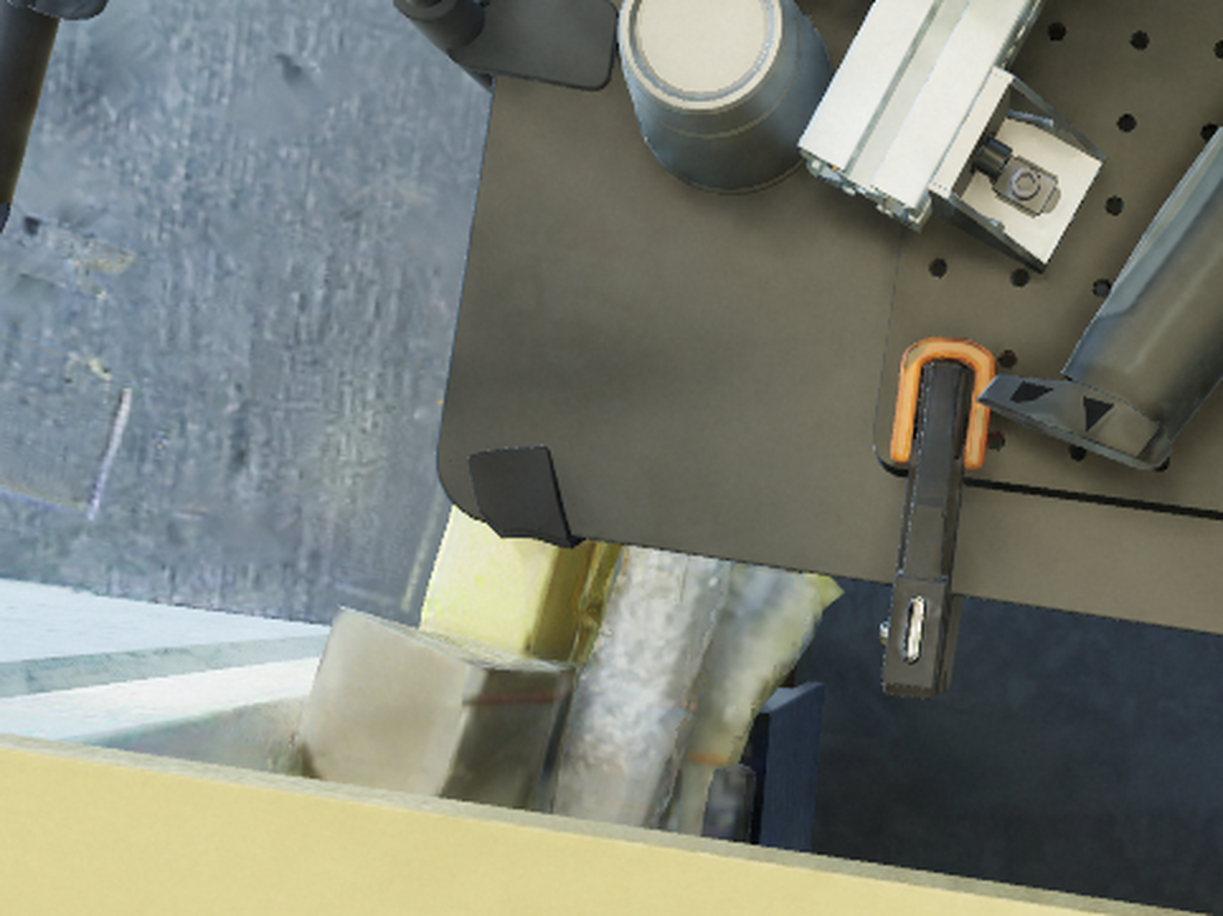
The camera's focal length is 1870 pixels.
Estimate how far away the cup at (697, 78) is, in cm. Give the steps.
Real size ≈ 5.9 cm
Endpoints: (634, 110), (811, 22)
Apparent size = √((811 − 634)² + (110 − 22)²) = 198 px
Depth = focal length × real size ÷ apparent size = 1870 × 5.9 ÷ 198 = 55.7 cm
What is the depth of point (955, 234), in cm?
57.9
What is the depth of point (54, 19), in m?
0.43
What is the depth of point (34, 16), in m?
0.42
